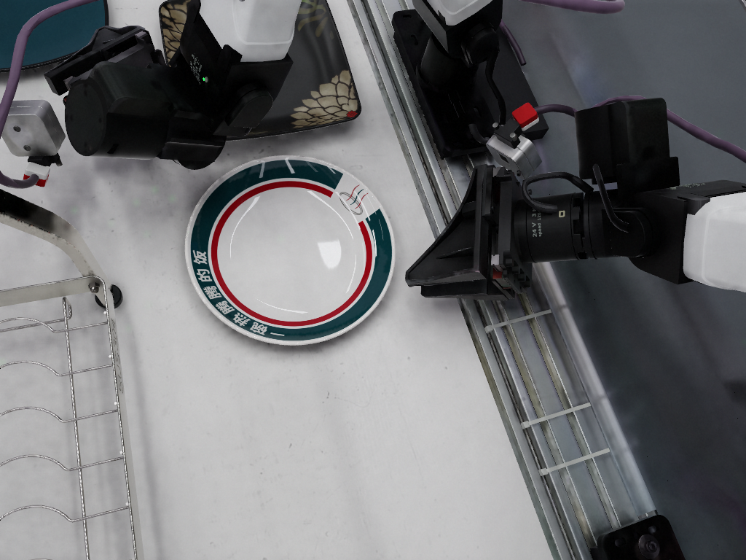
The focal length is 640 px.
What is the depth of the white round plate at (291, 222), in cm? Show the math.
Real size ≈ 20.5 cm
Opposite edges: (185, 250), (395, 250)
Size in the image = 395 − 185 = 210 px
Distance = focal length × real size / size in the image = 640 × 20.5 / 210 = 62.5 cm
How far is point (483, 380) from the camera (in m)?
0.628
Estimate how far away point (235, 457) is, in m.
0.565
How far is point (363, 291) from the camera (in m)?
0.629
